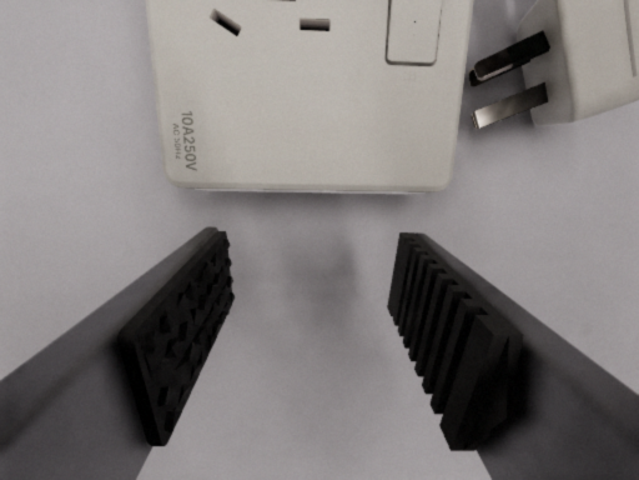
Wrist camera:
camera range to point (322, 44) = 7.0 centimetres.
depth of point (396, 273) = 7.0 centimetres.
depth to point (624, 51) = 6.3 centimetres.
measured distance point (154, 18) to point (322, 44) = 4.4 centimetres.
